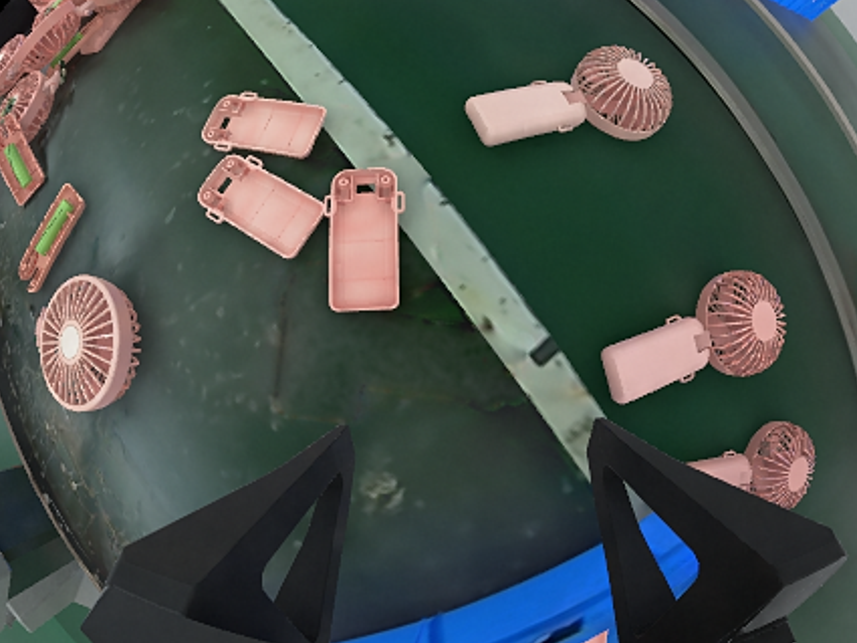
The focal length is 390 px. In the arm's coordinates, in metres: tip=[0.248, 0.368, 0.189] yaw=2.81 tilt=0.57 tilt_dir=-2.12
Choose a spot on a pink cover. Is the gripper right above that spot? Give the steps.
Pink cover: pixel (357, 265)
Spot straight below the gripper: (435, 401)
Offset right in the image ≈ -0.049 m
Offset up in the image ≈ 0.084 m
Image right, in the arm's axes = (cos(yaw), sin(yaw)) = (cos(2.81), sin(2.81)) = (-0.946, 0.326)
Image up, in the arm's axes = (-sin(yaw), cos(yaw)) = (-0.326, -0.946)
Move = offset right × image right + offset up × image up = -0.049 × (-0.946, 0.326) + 0.084 × (-0.326, -0.946) = (0.019, -0.095) m
Target = tip + move = (0.248, 0.368) + (0.019, -0.095) = (0.267, 0.273) m
Length of the move = √(0.019² + (-0.095)²) = 0.097 m
Lined up (within 0.02 m)? 0.097 ≥ 0.02, so no
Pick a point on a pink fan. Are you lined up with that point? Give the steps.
Pink fan: pixel (638, 365)
Spot straight below the gripper: (435, 401)
Offset right in the image ≈ 0.139 m
Offset up in the image ≈ 0.021 m
Image right, in the arm's axes = (cos(yaw), sin(yaw)) = (cos(2.81), sin(2.81)) = (-0.946, 0.326)
Image up, in the arm's axes = (-sin(yaw), cos(yaw)) = (-0.326, -0.946)
Move = offset right × image right + offset up × image up = 0.139 × (-0.946, 0.326) + 0.021 × (-0.326, -0.946) = (-0.138, 0.025) m
Target = tip + move = (0.248, 0.368) + (-0.138, 0.025) = (0.110, 0.393) m
Length of the move = √((-0.138)² + 0.025²) = 0.140 m
Lined up (within 0.02 m)? 0.140 ≥ 0.02, so no
